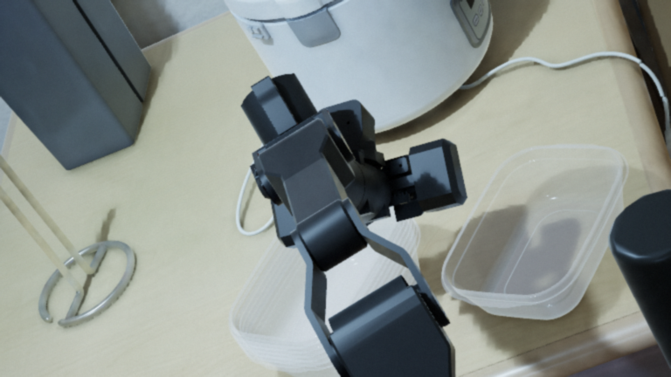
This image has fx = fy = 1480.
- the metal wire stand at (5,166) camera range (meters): 1.70
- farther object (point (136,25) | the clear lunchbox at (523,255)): point (136,25)
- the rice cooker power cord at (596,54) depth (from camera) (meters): 1.64
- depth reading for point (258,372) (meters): 1.54
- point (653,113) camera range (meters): 1.56
